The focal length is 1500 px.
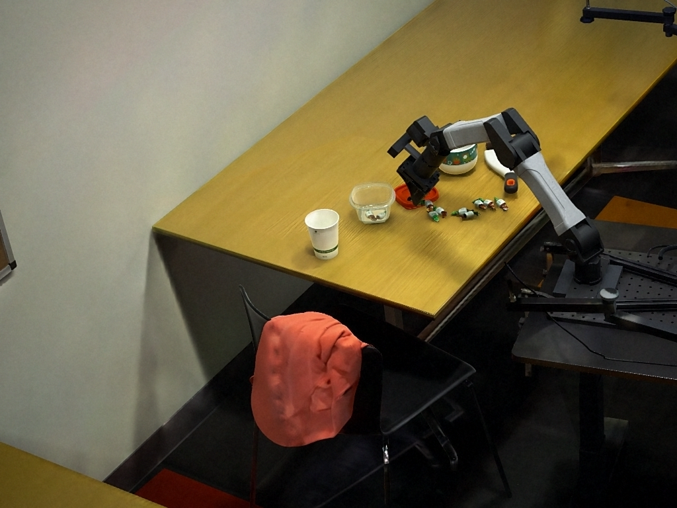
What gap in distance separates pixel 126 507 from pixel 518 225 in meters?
1.334

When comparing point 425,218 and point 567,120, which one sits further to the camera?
point 567,120

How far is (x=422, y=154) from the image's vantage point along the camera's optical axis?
3.874 meters

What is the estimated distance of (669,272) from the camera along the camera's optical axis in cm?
360.3

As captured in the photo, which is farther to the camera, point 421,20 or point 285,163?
point 421,20

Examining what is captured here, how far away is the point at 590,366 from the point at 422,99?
4.562 ft

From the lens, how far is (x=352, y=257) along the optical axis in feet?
12.776

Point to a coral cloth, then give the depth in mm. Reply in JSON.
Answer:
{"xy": [293, 353], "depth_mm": 3511}

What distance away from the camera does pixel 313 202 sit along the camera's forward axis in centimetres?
413.5

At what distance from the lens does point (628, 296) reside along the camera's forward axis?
3.585 m

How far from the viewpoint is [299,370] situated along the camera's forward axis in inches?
138.60

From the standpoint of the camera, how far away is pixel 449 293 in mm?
3723

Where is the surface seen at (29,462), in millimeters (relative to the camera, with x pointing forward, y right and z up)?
(3356, -690, -466)

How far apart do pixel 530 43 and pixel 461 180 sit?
0.826 meters

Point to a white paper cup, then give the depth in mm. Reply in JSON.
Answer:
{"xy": [325, 233], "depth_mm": 3841}

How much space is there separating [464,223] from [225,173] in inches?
29.62

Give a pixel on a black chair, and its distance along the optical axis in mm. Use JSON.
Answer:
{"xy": [384, 399], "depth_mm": 3835}

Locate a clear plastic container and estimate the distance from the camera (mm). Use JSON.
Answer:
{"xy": [370, 196], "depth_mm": 4059}

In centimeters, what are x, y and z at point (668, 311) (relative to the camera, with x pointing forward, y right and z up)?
(351.6, 77.1, -13.5)

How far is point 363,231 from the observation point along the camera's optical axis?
3.990 meters

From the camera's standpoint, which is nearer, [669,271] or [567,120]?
[669,271]
